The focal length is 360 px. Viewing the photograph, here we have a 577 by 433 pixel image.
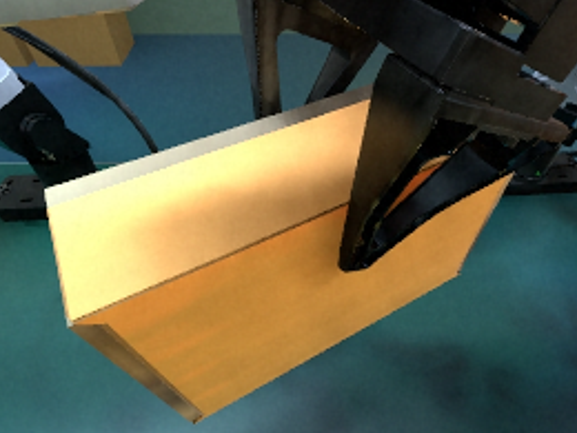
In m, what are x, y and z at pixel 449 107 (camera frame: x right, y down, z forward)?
(0.031, -0.020, 0.068)

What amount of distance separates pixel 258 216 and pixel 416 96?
5.8 cm

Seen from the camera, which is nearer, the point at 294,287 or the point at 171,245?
the point at 171,245

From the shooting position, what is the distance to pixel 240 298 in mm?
120

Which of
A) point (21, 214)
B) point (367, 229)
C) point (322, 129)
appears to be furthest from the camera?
point (21, 214)

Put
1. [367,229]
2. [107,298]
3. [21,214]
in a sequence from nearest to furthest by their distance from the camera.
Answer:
1. [107,298]
2. [367,229]
3. [21,214]

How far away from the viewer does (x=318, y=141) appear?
0.442 ft

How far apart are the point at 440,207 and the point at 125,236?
0.101m

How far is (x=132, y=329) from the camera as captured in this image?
10.5 centimetres

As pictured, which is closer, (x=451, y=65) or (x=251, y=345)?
(x=451, y=65)

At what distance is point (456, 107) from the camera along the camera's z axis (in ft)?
0.228

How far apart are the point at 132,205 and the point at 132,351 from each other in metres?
0.045

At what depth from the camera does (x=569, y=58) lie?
0.080 m

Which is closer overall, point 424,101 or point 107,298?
point 424,101

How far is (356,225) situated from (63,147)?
16.62 inches

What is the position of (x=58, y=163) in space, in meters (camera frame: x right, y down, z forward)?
(-0.259, -0.057, 0.447)

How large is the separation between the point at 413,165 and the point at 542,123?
37 mm

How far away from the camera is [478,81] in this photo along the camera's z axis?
6.9 cm

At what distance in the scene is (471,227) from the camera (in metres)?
0.175

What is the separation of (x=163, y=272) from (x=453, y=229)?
0.430ft

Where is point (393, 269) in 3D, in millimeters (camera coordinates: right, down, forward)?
(50, 26, 164)

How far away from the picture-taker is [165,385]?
13.8 centimetres

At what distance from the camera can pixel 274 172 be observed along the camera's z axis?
0.125 m
